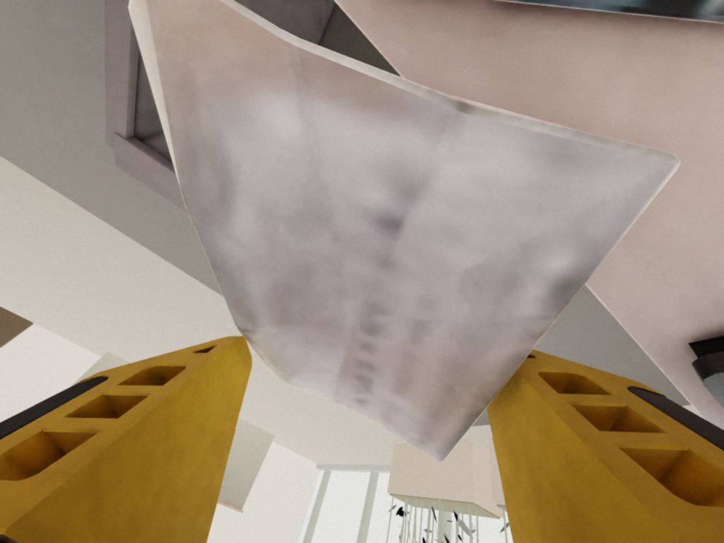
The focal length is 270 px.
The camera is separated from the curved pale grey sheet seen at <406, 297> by 62 mm.
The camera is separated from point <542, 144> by 42 mm.
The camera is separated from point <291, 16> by 508 mm.
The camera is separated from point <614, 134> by 102 mm.
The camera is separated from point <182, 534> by 62 mm.
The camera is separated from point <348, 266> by 63 mm.
